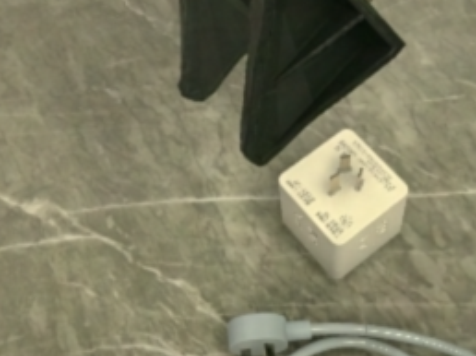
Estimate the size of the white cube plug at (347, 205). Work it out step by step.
Real size ≈ 7.9 cm
Endpoints: (306, 154), (380, 247)
Apparent size = √((380 - 306)² + (247 - 154)²) = 119 px
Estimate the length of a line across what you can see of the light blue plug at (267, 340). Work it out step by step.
Real size ≈ 5.0 cm
Endpoints: (234, 354), (309, 324)
Apparent size = √((309 - 234)² + (354 - 324)²) = 81 px
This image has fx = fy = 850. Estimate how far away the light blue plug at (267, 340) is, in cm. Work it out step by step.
Distance = focal length × real size / apparent size = 850 × 5.0 / 81 = 52.5 cm
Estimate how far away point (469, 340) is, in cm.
52.5
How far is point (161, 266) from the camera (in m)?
0.562
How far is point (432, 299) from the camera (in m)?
0.540
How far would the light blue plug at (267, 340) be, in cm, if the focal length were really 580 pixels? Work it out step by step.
Distance = focal length × real size / apparent size = 580 × 5.0 / 81 = 35.8 cm
